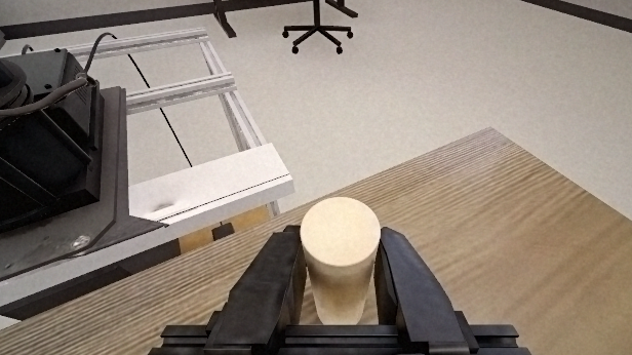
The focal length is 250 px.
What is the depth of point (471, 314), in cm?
16.3
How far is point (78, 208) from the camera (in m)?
0.205
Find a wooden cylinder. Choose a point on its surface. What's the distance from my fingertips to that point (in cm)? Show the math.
Where the fingertips would meet: pixel (340, 251), depth: about 10.9 cm
Wooden cylinder: pixel (347, 268), depth: about 8.4 cm
Ahead = object depth - fingertip depth = 8.4 - 10.9 = -2.5 cm
Right of the fingertips: about 0.2 cm
Down from the fingertips: about 0.0 cm
Total distance = sqrt(ahead^2 + right^2 + down^2) = sqrt((-2.5)^2 + 0.2^2 + 0.0^2) = 2.5 cm
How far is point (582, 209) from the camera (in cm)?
22.0
